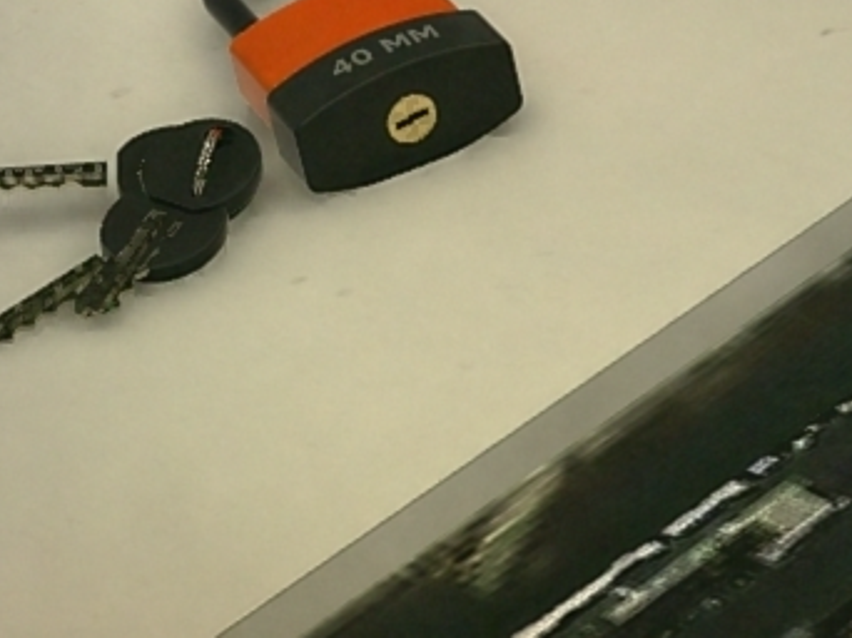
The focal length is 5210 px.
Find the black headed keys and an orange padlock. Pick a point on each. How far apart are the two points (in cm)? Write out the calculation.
Black headed keys: at (198, 175), depth ~ 98.4 cm
Orange padlock: at (394, 73), depth ~ 98.9 cm
Gap across the image ~ 4.2 cm
Depth gap = 98.9 - 98.4 = 0.5 cm
Total distance = sqrt(gap across the image**2 + depth gap**2) = sqrt(4.2**2 + 0.5**2) = 4.2 cm
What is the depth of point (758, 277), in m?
0.96
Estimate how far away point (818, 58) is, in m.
1.01
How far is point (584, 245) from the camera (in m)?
0.97
